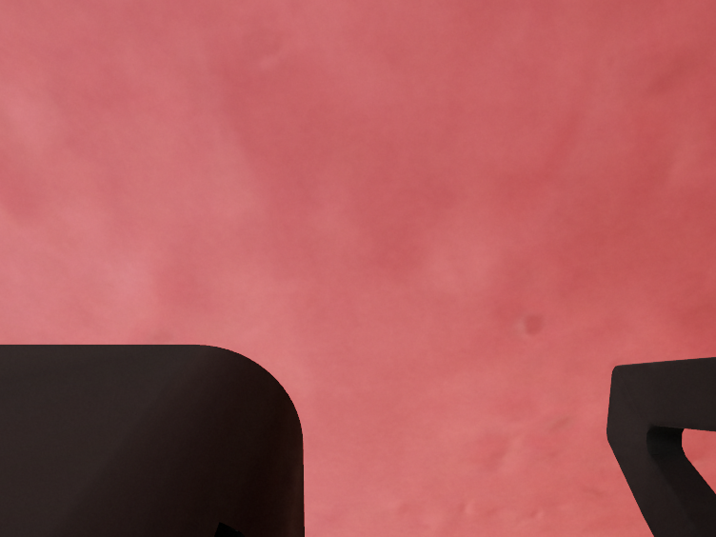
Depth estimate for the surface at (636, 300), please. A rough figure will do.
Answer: Its depth is about 20 cm.
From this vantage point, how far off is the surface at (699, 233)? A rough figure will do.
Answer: 19 cm.
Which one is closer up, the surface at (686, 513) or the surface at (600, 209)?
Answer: The surface at (686, 513) is closer.
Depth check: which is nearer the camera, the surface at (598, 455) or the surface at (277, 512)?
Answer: The surface at (277, 512), it seems.
